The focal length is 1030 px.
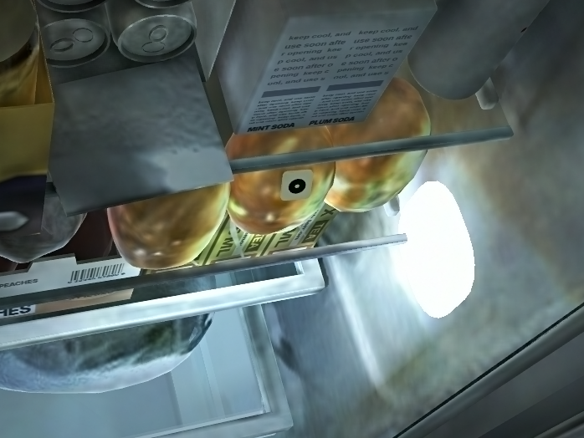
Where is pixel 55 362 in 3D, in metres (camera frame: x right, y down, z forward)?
(-0.220, 0.133, 0.959)

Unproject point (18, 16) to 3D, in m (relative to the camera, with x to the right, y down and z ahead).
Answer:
(-0.103, -0.076, 0.382)

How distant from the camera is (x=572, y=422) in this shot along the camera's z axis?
607 mm

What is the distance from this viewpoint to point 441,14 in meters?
0.59

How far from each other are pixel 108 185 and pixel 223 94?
0.312 ft

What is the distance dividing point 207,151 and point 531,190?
0.21m

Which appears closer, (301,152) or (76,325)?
(301,152)

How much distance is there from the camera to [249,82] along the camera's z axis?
544 mm

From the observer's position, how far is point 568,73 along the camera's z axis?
1.912ft

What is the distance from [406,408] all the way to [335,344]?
0.14 m

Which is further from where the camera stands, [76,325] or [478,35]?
[76,325]

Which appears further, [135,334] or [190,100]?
[135,334]

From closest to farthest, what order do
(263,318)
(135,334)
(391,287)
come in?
(391,287) < (135,334) < (263,318)

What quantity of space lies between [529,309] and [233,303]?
33.4 cm

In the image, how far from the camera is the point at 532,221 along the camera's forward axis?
2.090 feet

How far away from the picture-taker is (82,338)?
964 mm

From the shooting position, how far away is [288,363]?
1093mm

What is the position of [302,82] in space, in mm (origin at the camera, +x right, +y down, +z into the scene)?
(6, -73, 545)

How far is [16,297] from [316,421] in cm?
43.7

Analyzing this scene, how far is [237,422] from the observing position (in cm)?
105.2

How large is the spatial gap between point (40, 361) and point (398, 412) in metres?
0.34

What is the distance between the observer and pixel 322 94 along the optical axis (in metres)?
0.56

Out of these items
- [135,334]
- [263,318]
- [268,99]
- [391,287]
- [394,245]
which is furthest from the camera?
[263,318]
